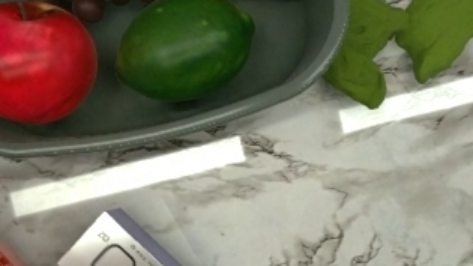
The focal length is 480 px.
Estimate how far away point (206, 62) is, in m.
0.280
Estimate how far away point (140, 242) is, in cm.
30.7
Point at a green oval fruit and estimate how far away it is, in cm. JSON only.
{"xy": [204, 53], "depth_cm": 27.7}
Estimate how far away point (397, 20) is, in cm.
31.9
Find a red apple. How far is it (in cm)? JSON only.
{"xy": [56, 77], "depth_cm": 27.4}
